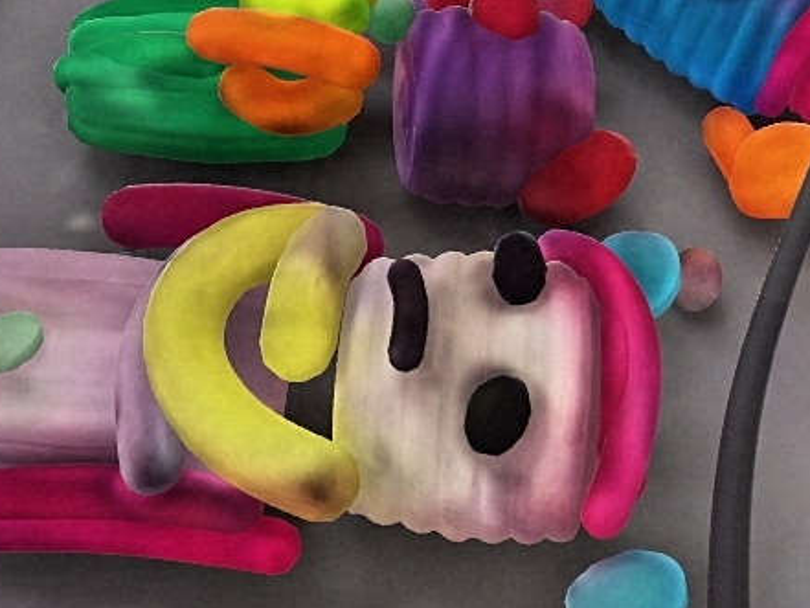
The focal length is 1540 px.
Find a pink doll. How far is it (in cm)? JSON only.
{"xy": [467, 368], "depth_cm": 17.2}
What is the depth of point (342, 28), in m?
0.215
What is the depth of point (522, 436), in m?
0.171
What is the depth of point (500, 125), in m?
0.216
